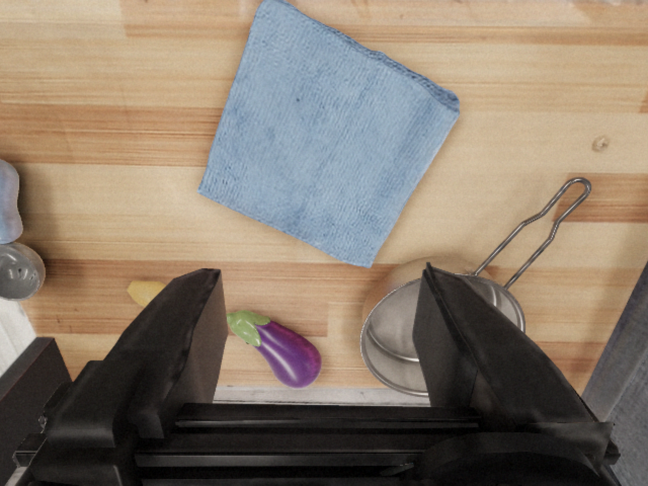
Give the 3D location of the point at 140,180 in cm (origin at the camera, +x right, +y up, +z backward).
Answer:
(-10.2, 3.4, -21.5)

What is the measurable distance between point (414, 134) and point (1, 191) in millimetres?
213

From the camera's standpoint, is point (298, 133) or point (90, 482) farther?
point (298, 133)

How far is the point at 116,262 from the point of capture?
241mm

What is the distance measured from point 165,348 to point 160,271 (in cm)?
18.4

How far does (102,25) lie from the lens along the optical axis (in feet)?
0.585

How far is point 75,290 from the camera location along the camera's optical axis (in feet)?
0.822

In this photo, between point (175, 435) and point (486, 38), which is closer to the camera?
point (175, 435)

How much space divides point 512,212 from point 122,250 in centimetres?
23.3

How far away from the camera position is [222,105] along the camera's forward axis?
19.6cm

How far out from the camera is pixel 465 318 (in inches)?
3.26

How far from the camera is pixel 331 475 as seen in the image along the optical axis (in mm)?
67

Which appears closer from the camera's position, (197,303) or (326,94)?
(197,303)

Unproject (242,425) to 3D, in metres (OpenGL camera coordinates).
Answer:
(-0.015, -0.033, -0.071)

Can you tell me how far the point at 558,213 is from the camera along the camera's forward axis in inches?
8.93

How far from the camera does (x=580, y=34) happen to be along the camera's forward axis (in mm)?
183

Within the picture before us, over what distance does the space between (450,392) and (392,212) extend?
14.7cm
